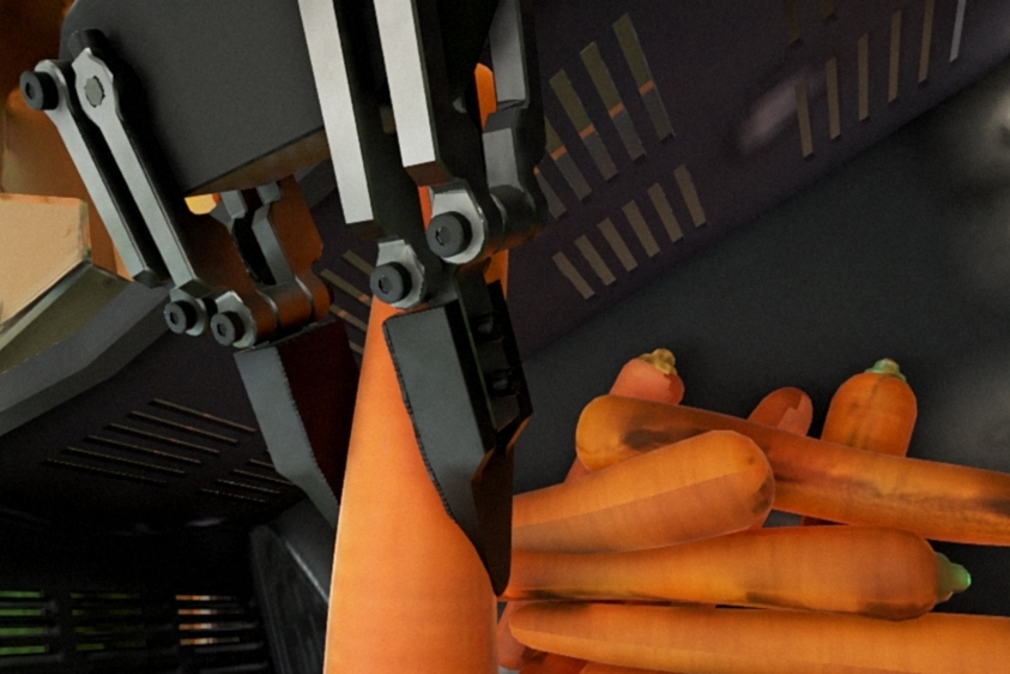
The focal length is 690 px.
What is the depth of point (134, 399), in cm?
33.6
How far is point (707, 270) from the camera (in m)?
0.386
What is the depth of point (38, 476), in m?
0.365
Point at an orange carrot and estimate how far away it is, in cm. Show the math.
Pixel: (616, 497)
Edge pixels: (629, 459), (651, 548)
Size in the image = √((651 − 629)² + (548 − 459)²) = 92 px
Actual size ≈ 3.9 cm
Depth = focal length × actual size / size in the image = 690 × 3.9 / 92 = 29.2 cm
